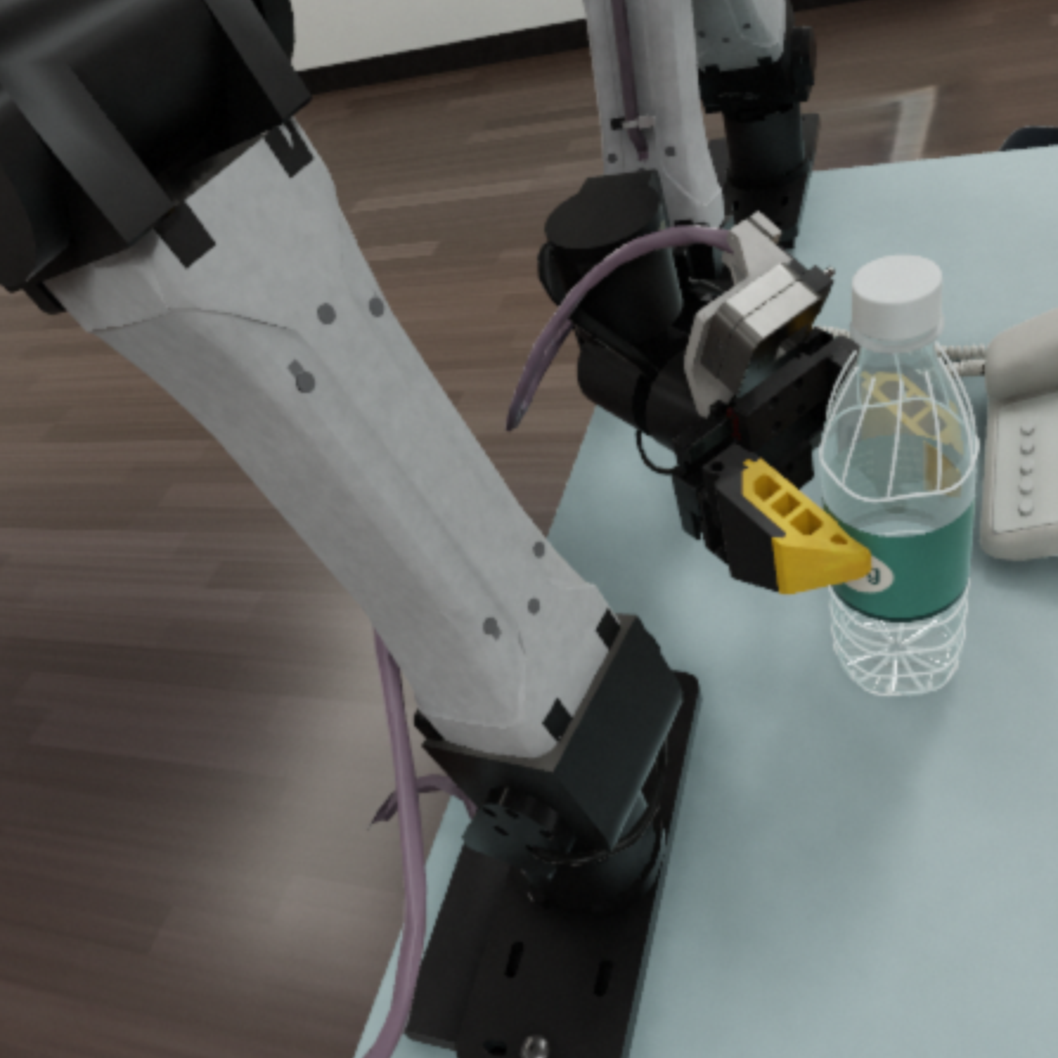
How wide should I open the fingers to get around the clear water bottle at (910,453)? Answer: Around 2.3 inches, I'd say.
How far into the scene is the clear water bottle at (910,453), counting from the camera? Answer: Looks like 14.4 inches.
